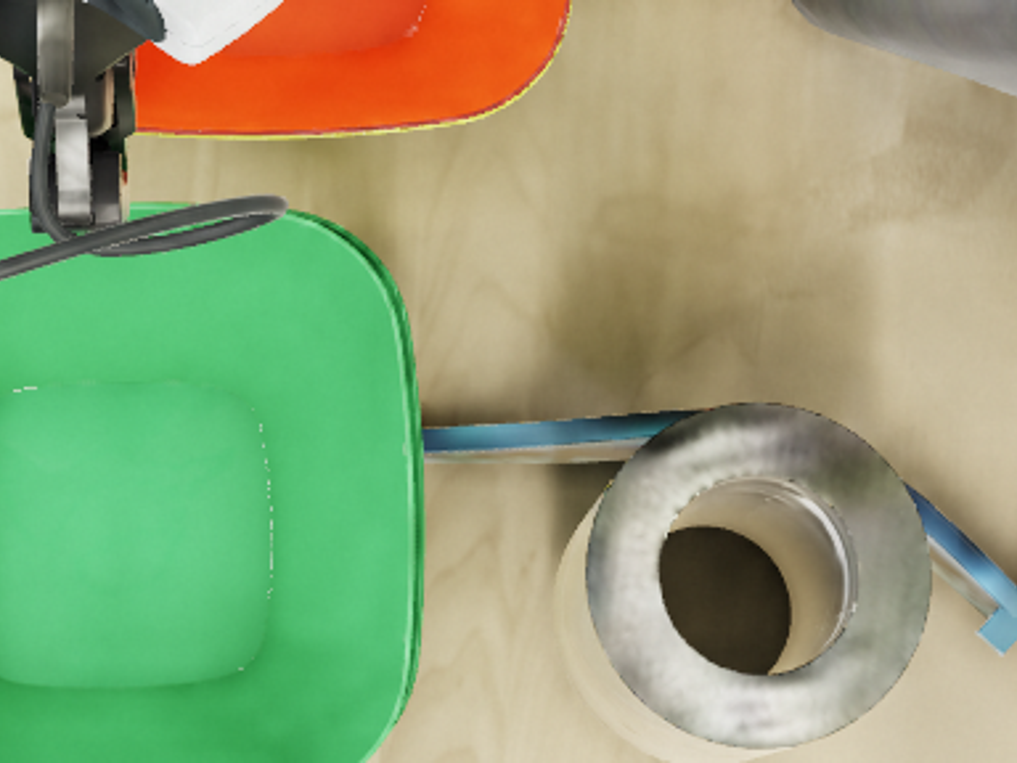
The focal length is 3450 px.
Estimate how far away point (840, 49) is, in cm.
125.0
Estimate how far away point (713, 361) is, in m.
1.232
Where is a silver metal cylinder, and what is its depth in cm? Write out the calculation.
Location: (621, 671)
Opposite edges: (683, 418), (793, 746)
Span in pixels = √((793 - 683)² + (746 - 418)²) = 346 px
True span ≈ 10.7 cm
Depth = focal length × true span / span in pixels = 3450 × 10.7 / 346 = 106.7 cm
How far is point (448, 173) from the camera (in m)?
1.237
